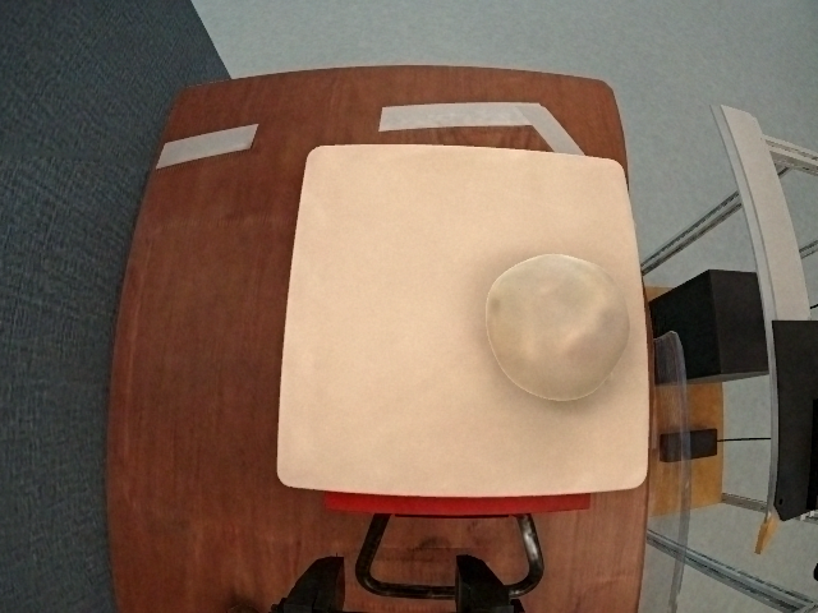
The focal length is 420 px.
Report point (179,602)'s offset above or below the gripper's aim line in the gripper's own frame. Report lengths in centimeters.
down by 8.3 cm

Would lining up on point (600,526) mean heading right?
yes

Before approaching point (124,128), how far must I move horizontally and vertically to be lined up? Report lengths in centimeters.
left by 22.3 cm, up by 27.7 cm

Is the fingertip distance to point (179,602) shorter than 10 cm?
no

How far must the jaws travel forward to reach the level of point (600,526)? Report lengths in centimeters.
6.2 cm

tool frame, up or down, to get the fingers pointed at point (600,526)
down

